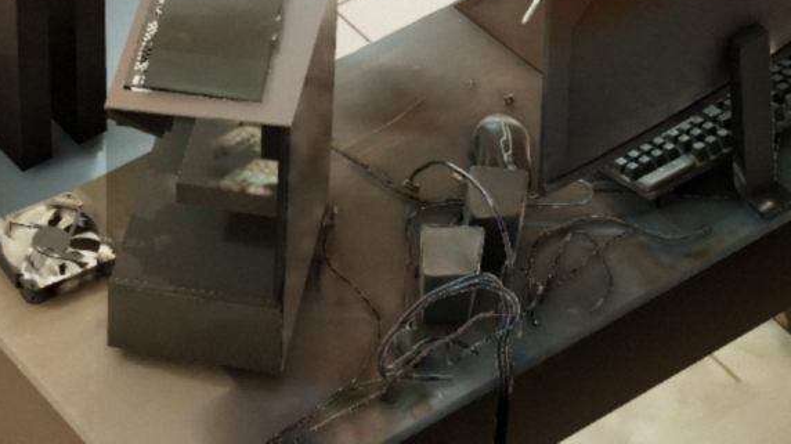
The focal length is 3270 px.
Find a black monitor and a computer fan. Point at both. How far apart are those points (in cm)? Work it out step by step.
Black monitor: pixel (694, 22), depth ≈ 368.9 cm
Computer fan: pixel (31, 274), depth ≈ 371.2 cm
Gap in the image plane ≈ 80.3 cm
Depth gap = 371.2 − 368.9 = 2.3 cm
Distance = √(gap in the image plane² + depth gap²) = √(80.3² + 2.3²) = 80.3 cm
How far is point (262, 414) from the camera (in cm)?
360.4
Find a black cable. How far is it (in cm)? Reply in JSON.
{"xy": [408, 186], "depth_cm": 382.4}
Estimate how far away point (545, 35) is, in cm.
358.3
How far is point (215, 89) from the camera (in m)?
3.400
